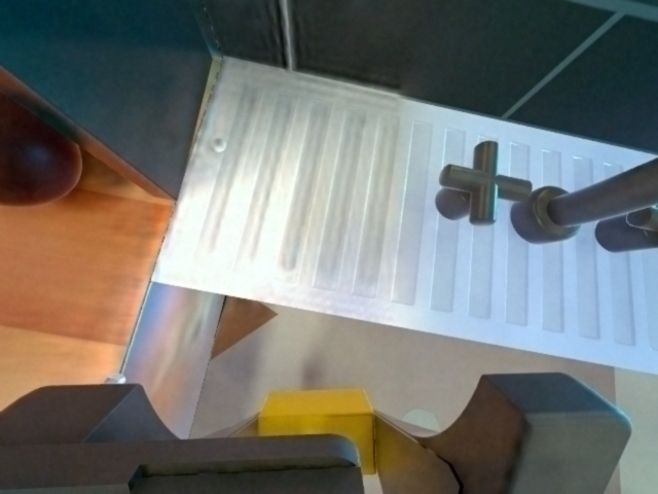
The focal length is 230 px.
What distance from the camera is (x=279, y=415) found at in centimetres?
11.8

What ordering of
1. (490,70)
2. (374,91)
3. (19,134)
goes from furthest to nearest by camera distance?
(374,91) > (490,70) > (19,134)

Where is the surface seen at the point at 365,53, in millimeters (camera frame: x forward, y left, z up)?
(105, -16, 87)

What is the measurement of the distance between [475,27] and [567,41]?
0.113 ft

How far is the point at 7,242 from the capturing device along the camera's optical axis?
9.6cm

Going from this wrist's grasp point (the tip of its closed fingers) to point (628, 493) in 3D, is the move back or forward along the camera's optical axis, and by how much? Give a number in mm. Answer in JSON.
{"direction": "forward", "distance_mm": 44}

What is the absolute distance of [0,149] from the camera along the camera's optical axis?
0.071m

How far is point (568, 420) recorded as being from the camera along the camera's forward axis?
0.039 m

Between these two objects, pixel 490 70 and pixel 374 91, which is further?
pixel 374 91

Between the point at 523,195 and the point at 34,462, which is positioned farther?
the point at 523,195

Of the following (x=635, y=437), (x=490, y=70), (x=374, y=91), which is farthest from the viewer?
(x=635, y=437)

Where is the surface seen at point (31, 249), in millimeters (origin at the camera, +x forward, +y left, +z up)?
(97, 123, -1)

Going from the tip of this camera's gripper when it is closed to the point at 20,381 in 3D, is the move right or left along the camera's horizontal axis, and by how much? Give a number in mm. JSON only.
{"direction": "left", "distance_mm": 108}

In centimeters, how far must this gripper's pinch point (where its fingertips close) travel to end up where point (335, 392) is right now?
1.7

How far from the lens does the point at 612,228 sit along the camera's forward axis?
11.1cm

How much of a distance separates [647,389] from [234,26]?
36.2cm

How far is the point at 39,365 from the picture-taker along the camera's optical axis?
0.089 meters

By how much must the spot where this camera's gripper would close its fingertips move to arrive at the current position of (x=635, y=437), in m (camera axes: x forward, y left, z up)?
(0.045, -0.246, -0.049)

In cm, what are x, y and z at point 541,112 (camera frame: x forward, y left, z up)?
(11.8, -10.7, 6.8)

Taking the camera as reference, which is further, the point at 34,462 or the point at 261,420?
the point at 261,420

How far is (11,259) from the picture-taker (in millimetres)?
95

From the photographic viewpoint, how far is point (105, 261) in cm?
9.8

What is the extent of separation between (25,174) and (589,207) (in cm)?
19.7

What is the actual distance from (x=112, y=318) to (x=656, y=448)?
35.5cm

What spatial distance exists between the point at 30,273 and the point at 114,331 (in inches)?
1.68

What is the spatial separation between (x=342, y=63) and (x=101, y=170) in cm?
12.1

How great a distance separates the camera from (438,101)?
0.401ft
